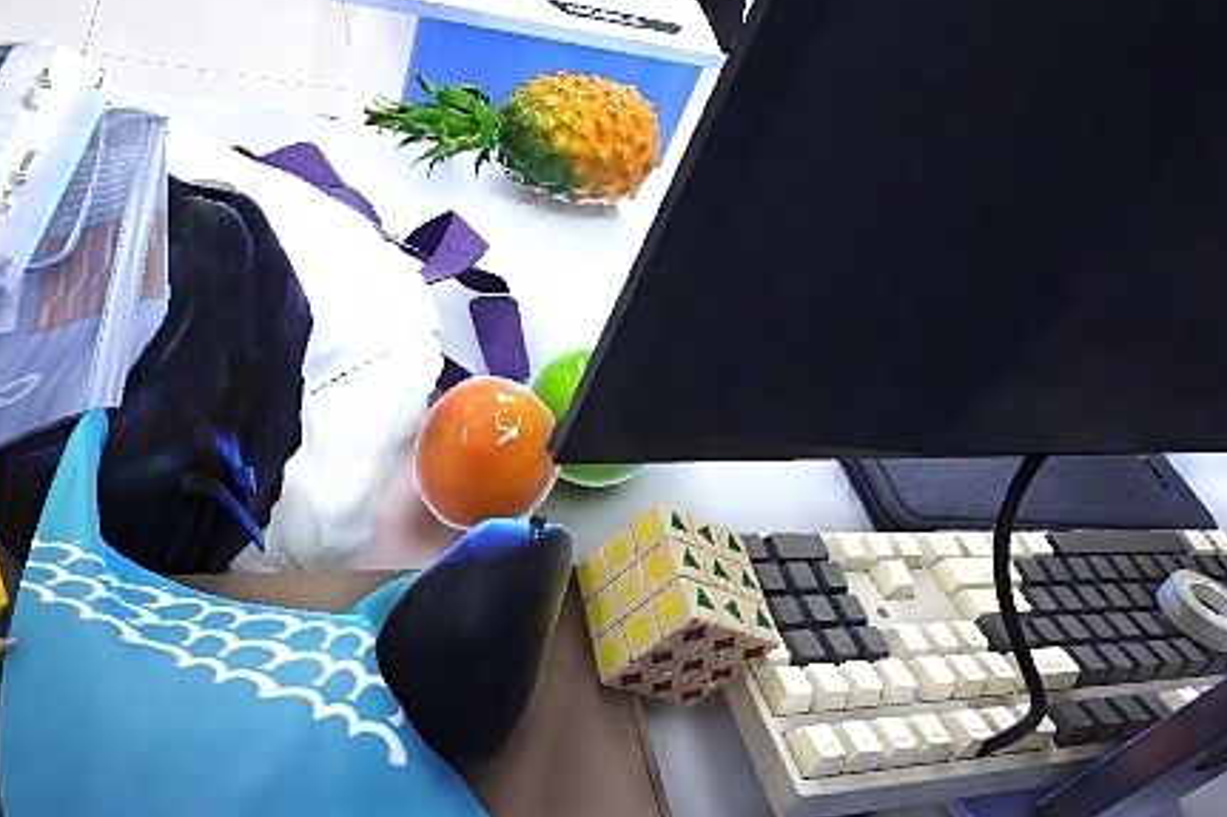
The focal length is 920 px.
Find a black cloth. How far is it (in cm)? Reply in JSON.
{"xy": [234, 428], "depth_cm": 39.3}
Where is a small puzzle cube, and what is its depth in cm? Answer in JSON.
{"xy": [681, 619], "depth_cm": 37.5}
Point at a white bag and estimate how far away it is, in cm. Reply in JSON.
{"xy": [345, 436], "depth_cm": 41.4}
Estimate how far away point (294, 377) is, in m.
0.428
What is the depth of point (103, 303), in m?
0.448
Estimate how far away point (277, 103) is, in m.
2.094
